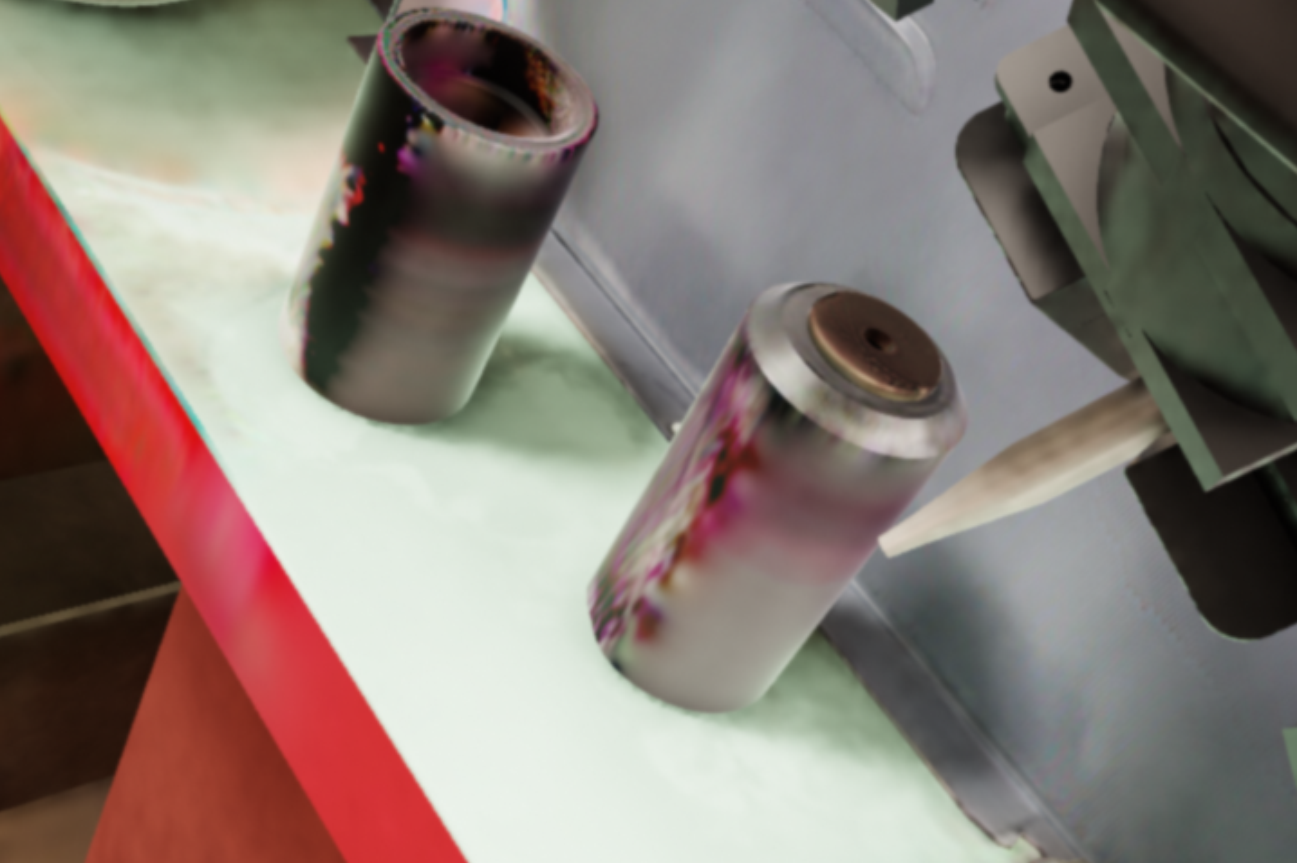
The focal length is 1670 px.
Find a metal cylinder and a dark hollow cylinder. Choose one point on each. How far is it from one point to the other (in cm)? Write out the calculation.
Metal cylinder: at (797, 529), depth ≈ 35.3 cm
Dark hollow cylinder: at (461, 231), depth ≈ 38.1 cm
Offset across the image ≈ 10.0 cm
Depth offset = 38.1 − 35.3 = 2.8 cm
Distance = √(offset across the image² + depth offset²) = √(10.0² + 2.8²) = 10.4 cm
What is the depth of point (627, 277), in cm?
49.2
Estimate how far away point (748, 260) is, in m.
0.457
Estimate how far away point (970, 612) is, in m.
0.425
